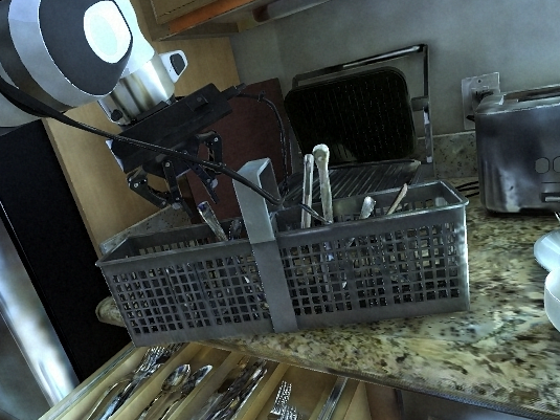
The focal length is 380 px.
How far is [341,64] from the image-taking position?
931 millimetres

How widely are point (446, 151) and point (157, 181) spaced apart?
67.8 centimetres

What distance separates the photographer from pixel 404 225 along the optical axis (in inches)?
17.81

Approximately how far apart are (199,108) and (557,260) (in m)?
0.510

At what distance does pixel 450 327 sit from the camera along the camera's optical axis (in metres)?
0.466

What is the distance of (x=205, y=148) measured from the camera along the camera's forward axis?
75.0cm

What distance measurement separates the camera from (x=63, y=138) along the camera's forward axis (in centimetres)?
66.8

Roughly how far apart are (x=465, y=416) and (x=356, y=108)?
0.601m

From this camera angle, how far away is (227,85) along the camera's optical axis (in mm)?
1078

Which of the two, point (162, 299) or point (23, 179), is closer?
point (162, 299)

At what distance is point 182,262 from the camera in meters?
0.498

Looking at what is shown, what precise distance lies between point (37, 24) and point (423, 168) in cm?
73.4

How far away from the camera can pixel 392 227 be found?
45.5 centimetres

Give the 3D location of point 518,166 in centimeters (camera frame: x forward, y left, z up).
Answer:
(64.6, -39.0, 7.3)

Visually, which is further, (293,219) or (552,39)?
(552,39)

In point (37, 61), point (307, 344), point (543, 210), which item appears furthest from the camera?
point (543, 210)

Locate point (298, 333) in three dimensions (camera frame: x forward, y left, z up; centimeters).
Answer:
(51.2, -2.4, -16.5)
